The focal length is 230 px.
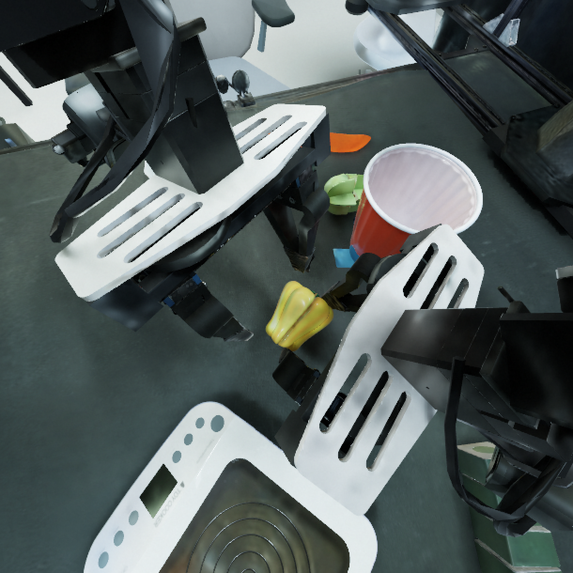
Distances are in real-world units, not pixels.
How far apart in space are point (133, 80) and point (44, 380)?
30.2cm

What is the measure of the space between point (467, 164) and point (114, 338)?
0.54m

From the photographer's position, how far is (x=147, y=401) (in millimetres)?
231

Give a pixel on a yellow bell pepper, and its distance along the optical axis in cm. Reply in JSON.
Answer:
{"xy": [284, 320], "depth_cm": 20.4}

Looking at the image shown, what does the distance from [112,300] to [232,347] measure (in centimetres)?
17.8

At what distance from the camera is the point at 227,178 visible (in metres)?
0.11

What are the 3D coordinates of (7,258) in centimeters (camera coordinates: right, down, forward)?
(-33.7, -3.4, 27.6)

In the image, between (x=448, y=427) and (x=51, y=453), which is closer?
(x=448, y=427)

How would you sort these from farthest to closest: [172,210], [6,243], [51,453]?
[6,243] → [51,453] → [172,210]

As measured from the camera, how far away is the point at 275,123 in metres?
0.13

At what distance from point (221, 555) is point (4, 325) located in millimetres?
313

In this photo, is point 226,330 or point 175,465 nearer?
point 226,330

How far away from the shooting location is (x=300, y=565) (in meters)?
0.17

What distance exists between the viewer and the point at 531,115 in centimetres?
36.4

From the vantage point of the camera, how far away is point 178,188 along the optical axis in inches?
4.38

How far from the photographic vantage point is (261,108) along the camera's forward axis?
1.275 ft

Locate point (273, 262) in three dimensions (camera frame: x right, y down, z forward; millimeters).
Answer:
(-17, -30, 291)

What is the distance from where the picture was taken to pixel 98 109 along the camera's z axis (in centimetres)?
12.1
